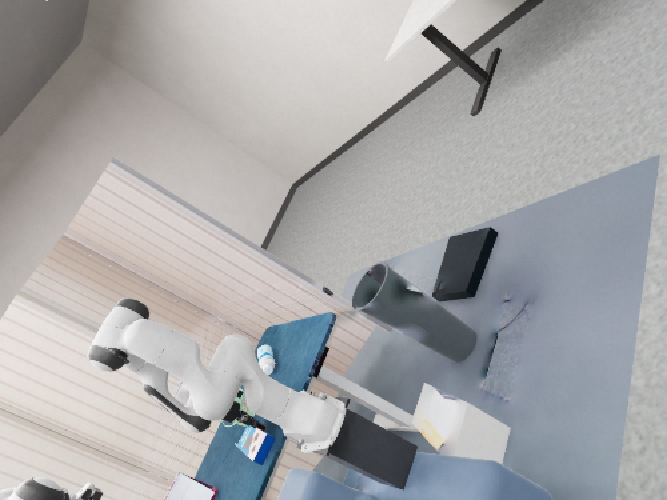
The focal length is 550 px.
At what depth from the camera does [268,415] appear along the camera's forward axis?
1.622m

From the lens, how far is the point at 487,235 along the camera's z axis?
279.3cm

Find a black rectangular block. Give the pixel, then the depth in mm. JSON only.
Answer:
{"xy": [459, 251], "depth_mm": 2928}

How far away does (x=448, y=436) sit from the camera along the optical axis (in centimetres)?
198.6

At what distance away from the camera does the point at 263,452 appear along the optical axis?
1.888 m

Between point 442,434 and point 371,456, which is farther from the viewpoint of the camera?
point 442,434

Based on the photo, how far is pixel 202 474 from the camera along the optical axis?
2.326 metres

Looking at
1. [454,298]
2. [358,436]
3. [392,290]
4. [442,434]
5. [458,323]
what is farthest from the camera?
[454,298]

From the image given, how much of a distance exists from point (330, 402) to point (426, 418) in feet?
1.999

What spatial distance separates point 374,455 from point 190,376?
0.621 metres

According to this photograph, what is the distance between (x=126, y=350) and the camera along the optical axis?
1537 mm

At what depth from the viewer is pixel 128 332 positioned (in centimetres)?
151.6

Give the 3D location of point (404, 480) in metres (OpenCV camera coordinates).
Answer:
(0.225, 0.728, 1.746)

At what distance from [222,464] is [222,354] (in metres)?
0.822

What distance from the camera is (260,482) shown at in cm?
182.8

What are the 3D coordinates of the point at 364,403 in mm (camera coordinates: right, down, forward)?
(139, 682, 2458)

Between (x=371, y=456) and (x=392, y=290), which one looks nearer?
(x=371, y=456)

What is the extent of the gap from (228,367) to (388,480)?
623 mm

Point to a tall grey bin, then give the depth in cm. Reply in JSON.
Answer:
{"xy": [427, 323], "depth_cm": 239.2}
